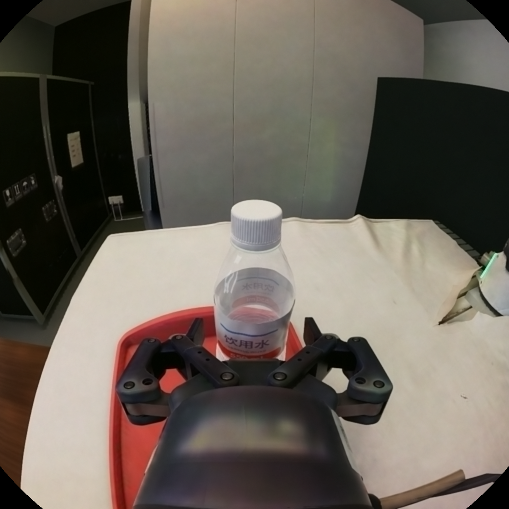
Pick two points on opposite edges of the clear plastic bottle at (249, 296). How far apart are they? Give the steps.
Real size ≈ 5.6 cm
Edge pixels: (213, 297), (295, 296)
Size in pixels = √((295 − 213)² + (297 − 296)²) = 82 px
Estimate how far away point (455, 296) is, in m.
0.36
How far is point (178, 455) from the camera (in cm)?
4.1
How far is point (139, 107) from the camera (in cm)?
85.0
